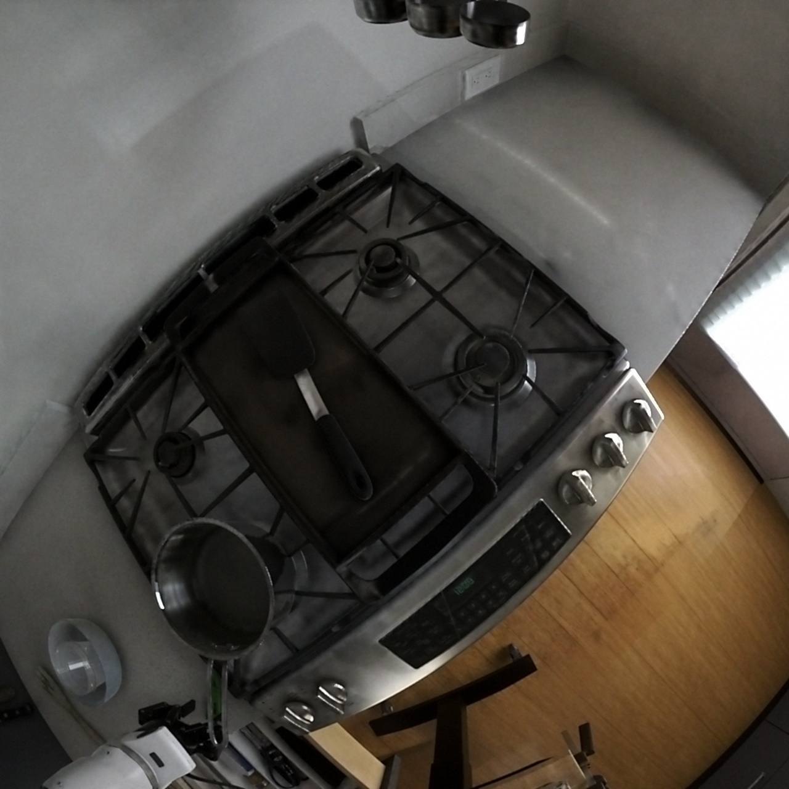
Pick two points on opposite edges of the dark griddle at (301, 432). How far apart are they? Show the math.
Physical size ~ 21.9 cm
Edges: (257, 472), (383, 361)
Size in pixels = sqrt((383 - 257)**2 + (472 - 361)**2) = 168 px
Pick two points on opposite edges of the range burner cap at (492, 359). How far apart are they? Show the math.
Physical size ~ 5.0 cm
Edges: (479, 346), (504, 371)
Size in pixels = sqrt((504 - 479)**2 + (371 - 346)**2) = 35 px
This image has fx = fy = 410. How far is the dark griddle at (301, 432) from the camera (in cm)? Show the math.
Depth = focal length * physical size / size in pixels = 410 * 21.9 / 168 = 53.4 cm
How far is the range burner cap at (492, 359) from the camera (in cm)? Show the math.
Depth = focal length * physical size / size in pixels = 410 * 5.0 / 35 = 58.6 cm
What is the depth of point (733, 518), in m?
1.218
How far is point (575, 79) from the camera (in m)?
0.729
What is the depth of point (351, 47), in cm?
48.6
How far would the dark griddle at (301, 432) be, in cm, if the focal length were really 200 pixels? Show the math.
Depth = focal length * physical size / size in pixels = 200 * 21.9 / 168 = 26.1 cm
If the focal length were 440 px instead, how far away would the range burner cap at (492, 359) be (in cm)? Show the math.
Depth = focal length * physical size / size in pixels = 440 * 5.0 / 35 = 62.9 cm
